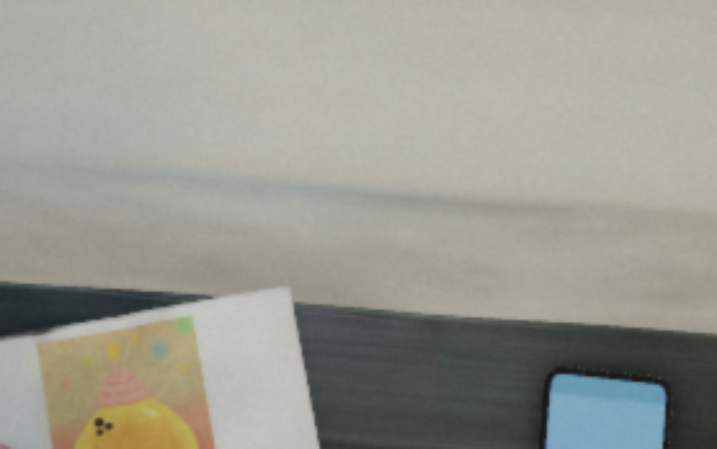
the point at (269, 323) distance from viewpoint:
1.36 metres
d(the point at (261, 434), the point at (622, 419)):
0.22 metres
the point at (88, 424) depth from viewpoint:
1.34 metres
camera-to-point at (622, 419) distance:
1.34 metres
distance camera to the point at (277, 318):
1.36 metres
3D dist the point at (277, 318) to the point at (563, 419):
0.19 metres
